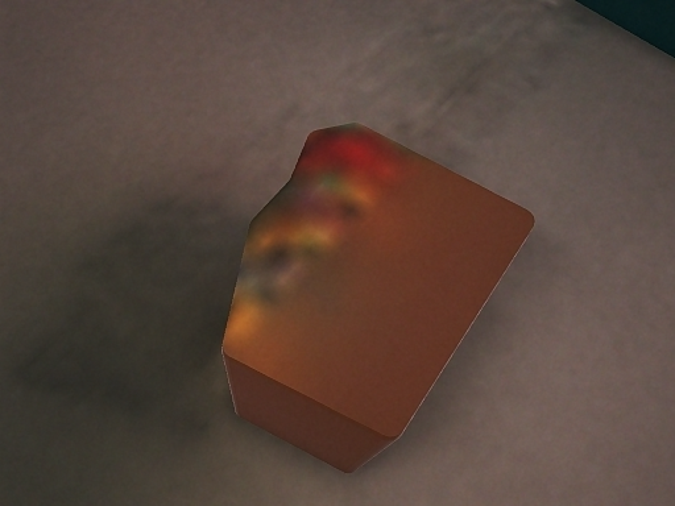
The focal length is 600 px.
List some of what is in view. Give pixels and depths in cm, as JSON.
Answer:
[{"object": "orange-brown block", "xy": [331, 245], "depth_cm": 35.0}]

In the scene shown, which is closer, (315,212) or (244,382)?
(244,382)

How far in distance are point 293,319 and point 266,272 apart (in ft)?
0.11

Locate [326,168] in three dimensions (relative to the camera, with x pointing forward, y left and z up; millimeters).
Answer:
(374, 7, 53)

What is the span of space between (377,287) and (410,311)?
0.02 metres

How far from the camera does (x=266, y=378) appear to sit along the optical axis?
12.65 inches

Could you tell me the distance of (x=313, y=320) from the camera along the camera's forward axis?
0.33m

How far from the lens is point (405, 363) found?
0.32 m

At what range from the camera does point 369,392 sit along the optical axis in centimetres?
31.3

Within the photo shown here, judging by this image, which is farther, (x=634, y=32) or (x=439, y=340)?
(x=634, y=32)

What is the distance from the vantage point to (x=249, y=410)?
0.36 metres

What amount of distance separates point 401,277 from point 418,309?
0.02 metres

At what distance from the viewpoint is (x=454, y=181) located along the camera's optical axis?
0.37 metres

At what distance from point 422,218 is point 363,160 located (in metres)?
0.05

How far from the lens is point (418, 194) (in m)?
0.36

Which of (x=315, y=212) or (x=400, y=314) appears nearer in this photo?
(x=400, y=314)

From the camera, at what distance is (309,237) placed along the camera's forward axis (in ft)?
1.16

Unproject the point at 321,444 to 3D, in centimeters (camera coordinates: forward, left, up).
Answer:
(35.0, 1.0, -11.2)
